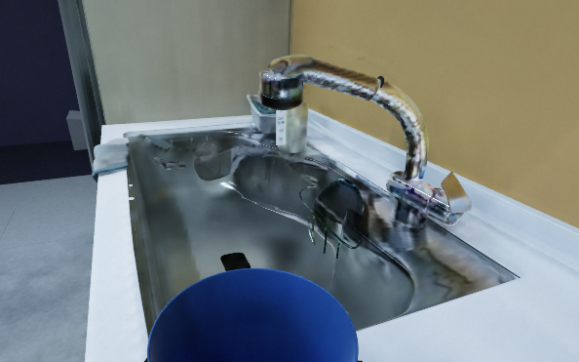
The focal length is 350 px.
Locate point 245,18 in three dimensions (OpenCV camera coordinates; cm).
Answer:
(-14.0, -50.1, 111.6)

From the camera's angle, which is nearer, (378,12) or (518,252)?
(518,252)

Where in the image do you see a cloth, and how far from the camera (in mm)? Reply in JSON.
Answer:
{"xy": [102, 161], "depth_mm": 742}

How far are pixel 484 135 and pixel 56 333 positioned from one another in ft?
5.318

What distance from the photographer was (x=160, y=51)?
3.433ft

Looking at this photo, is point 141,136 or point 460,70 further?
point 141,136

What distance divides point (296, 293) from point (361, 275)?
16.94 inches

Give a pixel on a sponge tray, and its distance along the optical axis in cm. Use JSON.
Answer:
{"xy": [260, 120], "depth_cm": 109.5}

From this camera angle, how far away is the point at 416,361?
335 mm

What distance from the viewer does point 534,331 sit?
1.251ft

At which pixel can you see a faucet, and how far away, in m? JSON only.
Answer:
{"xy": [278, 80], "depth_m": 0.452}

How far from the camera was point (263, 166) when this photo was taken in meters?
1.013

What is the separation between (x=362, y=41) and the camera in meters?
0.878

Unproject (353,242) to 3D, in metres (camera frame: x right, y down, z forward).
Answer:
(0.107, 0.105, 0.598)

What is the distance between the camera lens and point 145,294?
1.372 feet

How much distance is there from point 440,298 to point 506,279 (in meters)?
0.113

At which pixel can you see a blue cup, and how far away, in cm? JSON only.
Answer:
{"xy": [277, 337], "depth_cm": 19.6}

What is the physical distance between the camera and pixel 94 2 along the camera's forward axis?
3.072 ft

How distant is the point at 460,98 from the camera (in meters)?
0.650

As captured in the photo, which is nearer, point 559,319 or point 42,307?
point 559,319

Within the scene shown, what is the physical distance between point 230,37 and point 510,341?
1.053 meters
